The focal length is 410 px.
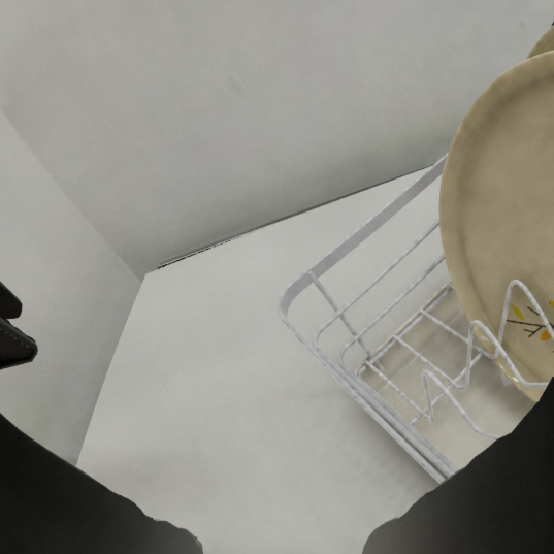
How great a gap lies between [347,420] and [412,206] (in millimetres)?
282

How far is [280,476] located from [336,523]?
70mm

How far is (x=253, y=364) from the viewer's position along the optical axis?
0.439 m

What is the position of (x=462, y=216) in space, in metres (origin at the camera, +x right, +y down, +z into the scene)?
(0.121, -0.039, 0.246)

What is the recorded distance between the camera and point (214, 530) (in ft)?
1.038

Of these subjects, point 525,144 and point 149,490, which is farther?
point 149,490

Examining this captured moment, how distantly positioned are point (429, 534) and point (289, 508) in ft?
1.057

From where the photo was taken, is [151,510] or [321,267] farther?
[151,510]

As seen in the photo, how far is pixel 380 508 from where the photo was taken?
269 millimetres

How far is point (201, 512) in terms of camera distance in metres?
0.336

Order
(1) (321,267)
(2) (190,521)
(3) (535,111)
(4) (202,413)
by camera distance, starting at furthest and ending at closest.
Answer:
(4) (202,413), (2) (190,521), (1) (321,267), (3) (535,111)

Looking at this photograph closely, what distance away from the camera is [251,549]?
0.950ft

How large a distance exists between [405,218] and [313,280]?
0.265 metres

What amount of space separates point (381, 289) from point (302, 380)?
4.94 inches

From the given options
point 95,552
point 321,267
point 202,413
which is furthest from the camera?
point 202,413

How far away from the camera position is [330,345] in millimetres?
406

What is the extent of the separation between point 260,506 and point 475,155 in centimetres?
31.7

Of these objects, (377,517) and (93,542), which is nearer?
(93,542)

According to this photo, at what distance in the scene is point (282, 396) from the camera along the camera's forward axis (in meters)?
0.390

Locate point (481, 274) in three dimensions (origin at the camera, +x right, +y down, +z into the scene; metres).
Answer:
(0.134, 0.000, 0.248)

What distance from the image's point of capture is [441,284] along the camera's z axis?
0.386 metres

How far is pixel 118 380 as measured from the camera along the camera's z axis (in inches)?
21.18

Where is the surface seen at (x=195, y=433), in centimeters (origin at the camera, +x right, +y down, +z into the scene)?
(-8.7, 16.6, 40.8)
